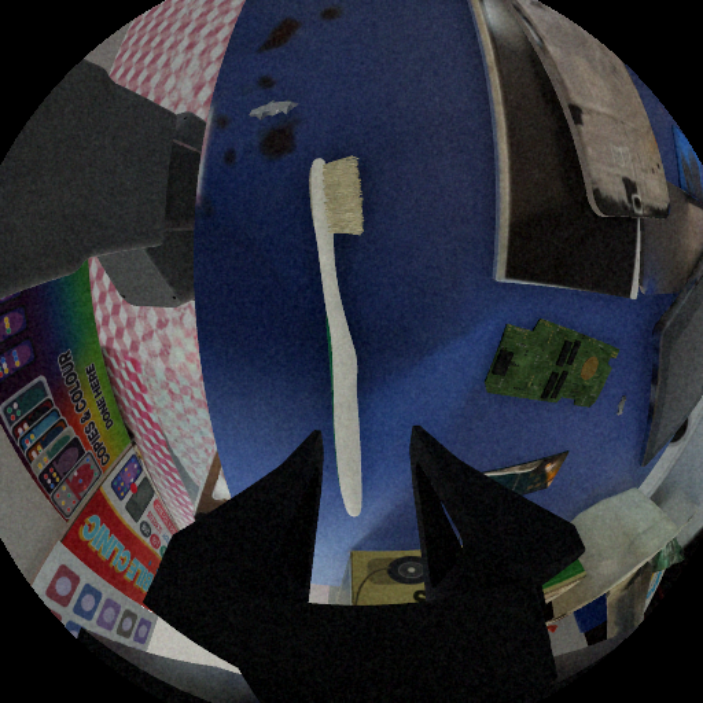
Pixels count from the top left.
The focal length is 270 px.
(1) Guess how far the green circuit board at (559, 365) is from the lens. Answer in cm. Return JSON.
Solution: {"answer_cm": 11.4}
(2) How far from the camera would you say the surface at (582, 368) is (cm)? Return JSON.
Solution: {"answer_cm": 11.5}
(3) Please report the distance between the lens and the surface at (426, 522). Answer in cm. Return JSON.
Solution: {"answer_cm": 8.0}
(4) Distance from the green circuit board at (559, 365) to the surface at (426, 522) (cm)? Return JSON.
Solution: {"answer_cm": 10.3}
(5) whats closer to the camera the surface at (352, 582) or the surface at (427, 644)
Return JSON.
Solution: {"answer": "surface at (427, 644)"}
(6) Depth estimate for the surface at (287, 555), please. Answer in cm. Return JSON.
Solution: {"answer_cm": 7.6}
